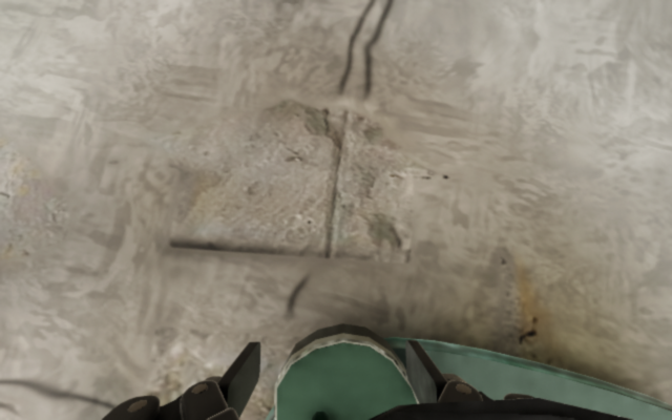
[INFO] lateral correction for point [126, 343]: left
[INFO] left-right and up-down from the tool axis to point [665, 59]: 34.1 cm right and 25.0 cm up
[INFO] end effector centering move for point [641, 63]: 31.6 cm right and 24.6 cm up
[INFO] TCP approach offset of point [665, 59]: 5.4 cm
[INFO] viewer distance to point [126, 343]: 19.1 cm
